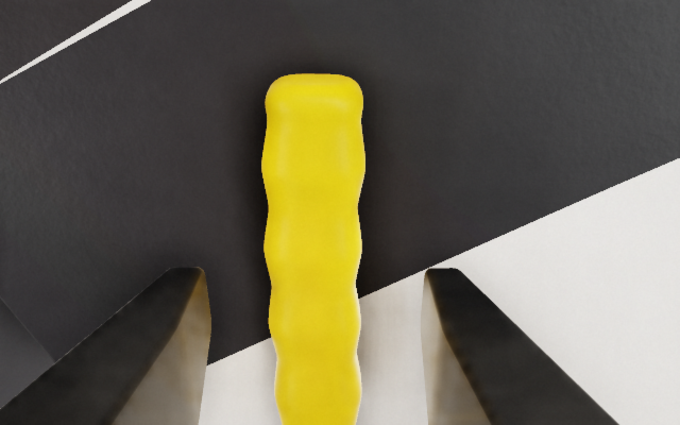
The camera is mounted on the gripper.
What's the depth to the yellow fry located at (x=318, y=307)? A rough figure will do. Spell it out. Nine centimetres.
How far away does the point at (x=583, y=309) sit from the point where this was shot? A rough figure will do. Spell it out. Ten centimetres.
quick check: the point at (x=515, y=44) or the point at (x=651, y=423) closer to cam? The point at (x=515, y=44).
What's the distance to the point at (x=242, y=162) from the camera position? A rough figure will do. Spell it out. Nine centimetres.
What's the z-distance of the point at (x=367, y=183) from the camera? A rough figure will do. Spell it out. Nine centimetres.
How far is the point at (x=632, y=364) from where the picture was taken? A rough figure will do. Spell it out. Ten centimetres.
